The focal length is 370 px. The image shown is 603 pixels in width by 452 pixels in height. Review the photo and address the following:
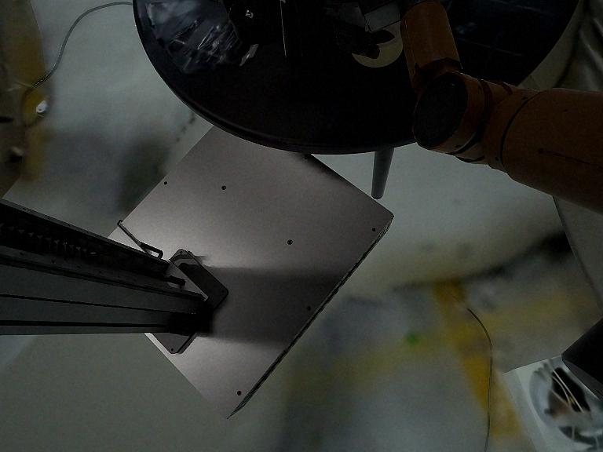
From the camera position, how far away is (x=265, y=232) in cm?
89.9

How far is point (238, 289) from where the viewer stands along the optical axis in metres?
0.869

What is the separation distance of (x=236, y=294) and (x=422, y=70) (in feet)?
2.119

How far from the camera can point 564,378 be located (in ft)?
3.137

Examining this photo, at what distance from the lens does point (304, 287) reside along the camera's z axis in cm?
85.0

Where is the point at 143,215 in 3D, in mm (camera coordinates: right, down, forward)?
(-414, -28, 954)

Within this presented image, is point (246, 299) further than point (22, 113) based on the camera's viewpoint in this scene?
No

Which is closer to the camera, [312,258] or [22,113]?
[312,258]

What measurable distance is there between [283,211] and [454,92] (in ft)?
1.980

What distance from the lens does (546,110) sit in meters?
0.288

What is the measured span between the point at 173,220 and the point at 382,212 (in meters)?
0.527

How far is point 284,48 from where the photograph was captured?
0.672 meters

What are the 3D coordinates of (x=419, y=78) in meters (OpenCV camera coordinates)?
(0.125, -0.156, 0.386)

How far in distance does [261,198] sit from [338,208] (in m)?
0.198

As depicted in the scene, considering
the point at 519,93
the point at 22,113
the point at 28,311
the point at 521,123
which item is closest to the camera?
the point at 521,123

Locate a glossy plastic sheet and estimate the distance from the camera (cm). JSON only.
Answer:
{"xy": [192, 45], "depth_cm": 71.6}

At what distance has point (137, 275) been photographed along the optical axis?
72.1 centimetres

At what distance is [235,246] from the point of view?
0.899 meters
